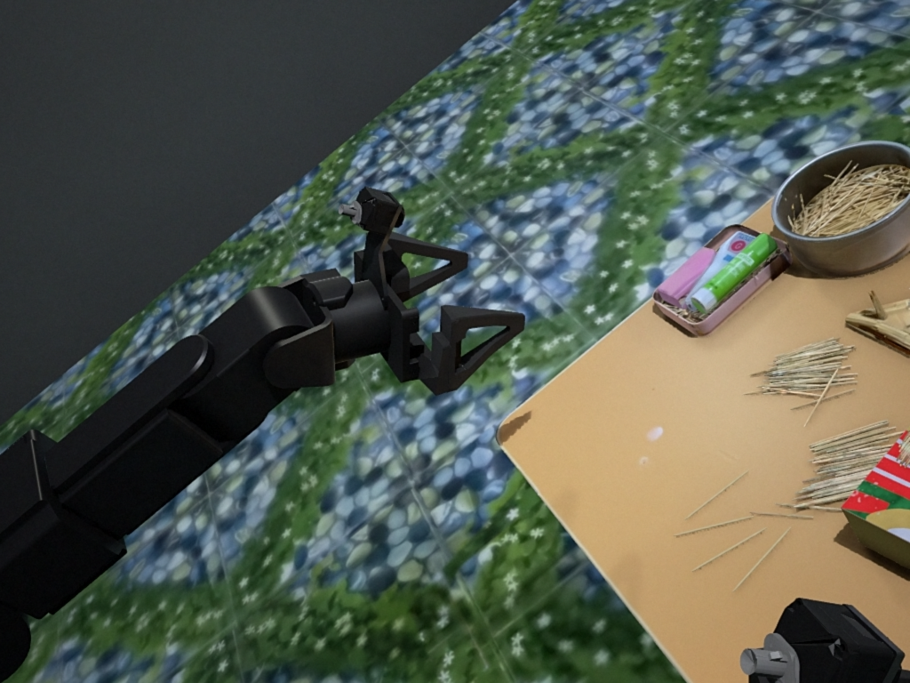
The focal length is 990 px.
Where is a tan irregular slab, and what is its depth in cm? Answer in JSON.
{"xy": [876, 321], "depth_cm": 73.5}
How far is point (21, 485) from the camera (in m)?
0.709
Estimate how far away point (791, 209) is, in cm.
84.5
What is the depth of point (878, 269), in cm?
77.7
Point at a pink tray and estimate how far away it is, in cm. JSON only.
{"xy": [718, 317], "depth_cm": 82.7}
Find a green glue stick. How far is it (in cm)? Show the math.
Position in the image: (746, 256)
Edge pixels: (722, 283), (772, 238)
Size in pixels = √((772 − 722)² + (283 − 238)²) = 67 px
True size ≈ 5.7 cm
Depth = focal length × true size ÷ size in pixels = 990 × 5.7 ÷ 67 = 84.2 cm
